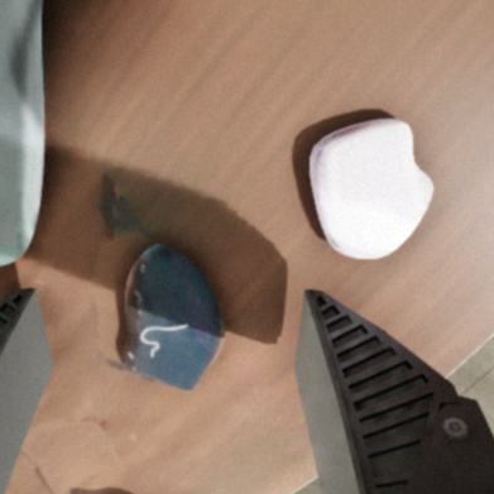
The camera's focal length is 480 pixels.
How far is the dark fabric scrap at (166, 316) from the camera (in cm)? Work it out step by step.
True size ≈ 2.6 cm
Edge pixels: (125, 316), (222, 318)
Size in the image = sqrt((222 - 125)^2 + (318 - 316)^2) = 97 px
Depth = focal length * true size / size in the image = 480 * 2.6 / 97 = 12.9 cm
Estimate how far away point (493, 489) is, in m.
0.064
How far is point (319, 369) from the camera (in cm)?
10.2
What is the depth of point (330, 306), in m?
0.112
